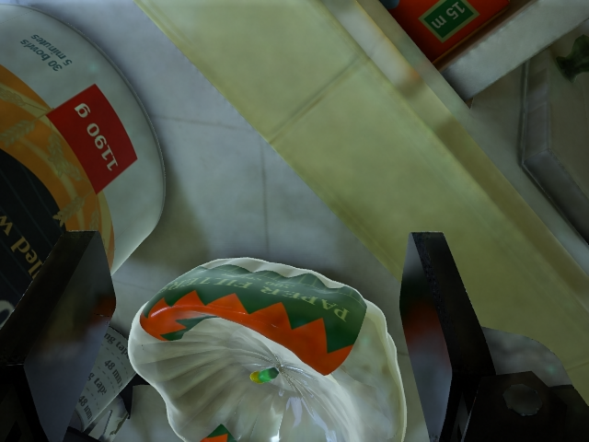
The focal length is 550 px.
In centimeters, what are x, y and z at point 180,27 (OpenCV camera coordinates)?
(-4.3, -7.3, 20.7)

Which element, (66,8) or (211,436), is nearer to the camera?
(66,8)

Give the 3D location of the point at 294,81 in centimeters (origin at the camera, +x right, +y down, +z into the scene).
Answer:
(0.0, -5.2, 20.4)

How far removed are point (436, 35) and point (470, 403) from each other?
0.275 meters

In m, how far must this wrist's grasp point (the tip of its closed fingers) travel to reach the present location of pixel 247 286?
0.092

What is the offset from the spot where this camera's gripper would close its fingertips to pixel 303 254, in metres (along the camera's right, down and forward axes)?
(0.012, 0.008, 0.131)

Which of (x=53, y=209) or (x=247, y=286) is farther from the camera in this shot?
(x=247, y=286)

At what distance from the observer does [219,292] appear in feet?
0.685

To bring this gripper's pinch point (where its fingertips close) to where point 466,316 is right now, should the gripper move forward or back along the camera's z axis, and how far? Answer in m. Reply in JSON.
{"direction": "back", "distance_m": 0.032}

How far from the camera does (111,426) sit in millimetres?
377

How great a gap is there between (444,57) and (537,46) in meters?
0.058

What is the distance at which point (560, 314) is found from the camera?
0.222 meters

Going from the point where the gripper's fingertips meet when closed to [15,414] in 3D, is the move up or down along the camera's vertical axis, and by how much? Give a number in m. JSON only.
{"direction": "down", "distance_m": 0.022}

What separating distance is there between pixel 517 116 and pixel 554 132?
0.103 ft

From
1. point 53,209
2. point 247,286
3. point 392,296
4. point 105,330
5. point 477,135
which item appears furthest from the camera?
point 477,135

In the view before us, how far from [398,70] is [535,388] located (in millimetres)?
156

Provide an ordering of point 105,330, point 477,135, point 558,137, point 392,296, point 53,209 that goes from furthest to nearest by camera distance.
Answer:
point 558,137, point 477,135, point 392,296, point 53,209, point 105,330

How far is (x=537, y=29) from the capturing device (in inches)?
10.67

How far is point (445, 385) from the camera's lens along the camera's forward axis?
86 millimetres

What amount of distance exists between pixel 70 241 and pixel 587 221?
0.988 ft

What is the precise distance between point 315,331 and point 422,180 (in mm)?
70

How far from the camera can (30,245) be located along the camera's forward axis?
18.3cm

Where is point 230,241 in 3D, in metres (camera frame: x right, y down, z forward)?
(-0.031, 0.010, 0.266)

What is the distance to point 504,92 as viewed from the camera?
1.179ft

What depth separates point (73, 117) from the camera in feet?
0.674

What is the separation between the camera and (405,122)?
200 mm

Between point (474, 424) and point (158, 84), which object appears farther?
point (158, 84)
